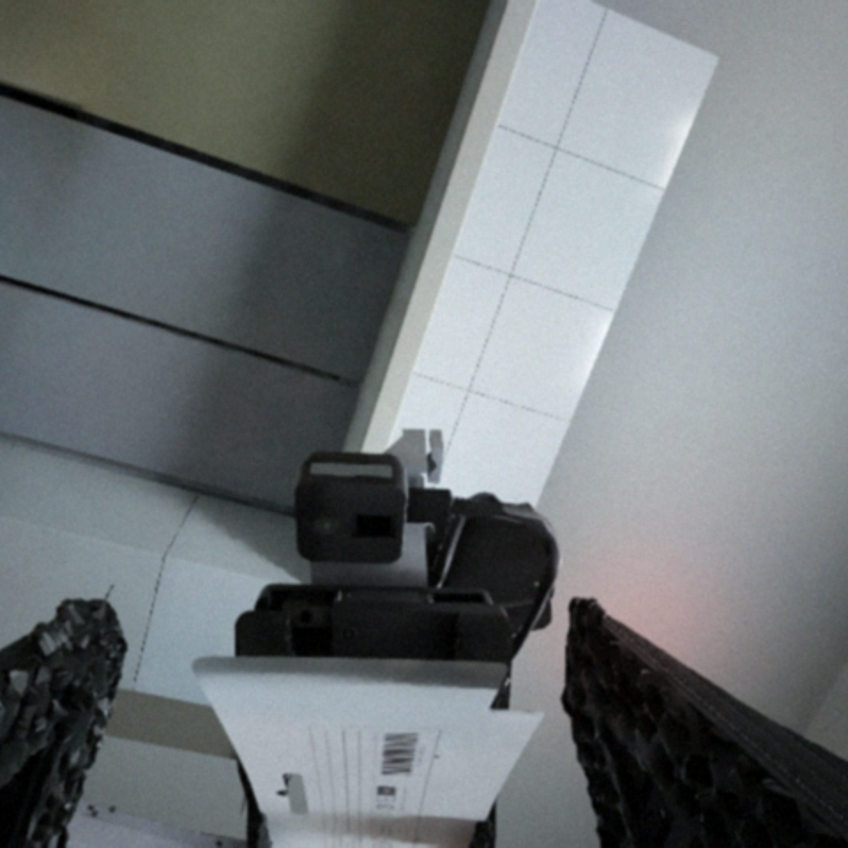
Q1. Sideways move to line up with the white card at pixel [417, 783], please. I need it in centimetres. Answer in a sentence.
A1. With respect to the gripper tips, the lateral displacement of the white card at pixel [417, 783] is 1.6 centimetres right.

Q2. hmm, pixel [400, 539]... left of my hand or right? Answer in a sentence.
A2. Aligning the TCP with pixel [400, 539] requires a shift to the right.

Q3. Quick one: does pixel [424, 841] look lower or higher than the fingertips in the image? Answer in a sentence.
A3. Pixel [424, 841] is lower in the image.

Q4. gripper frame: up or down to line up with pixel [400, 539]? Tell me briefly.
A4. You'd move down.

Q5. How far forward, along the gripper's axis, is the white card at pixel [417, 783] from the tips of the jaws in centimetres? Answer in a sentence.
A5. In the gripper's forward direction, the gap from the tips to the white card at pixel [417, 783] measures 1.5 centimetres.

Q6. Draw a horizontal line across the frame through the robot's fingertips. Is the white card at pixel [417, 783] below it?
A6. Yes.

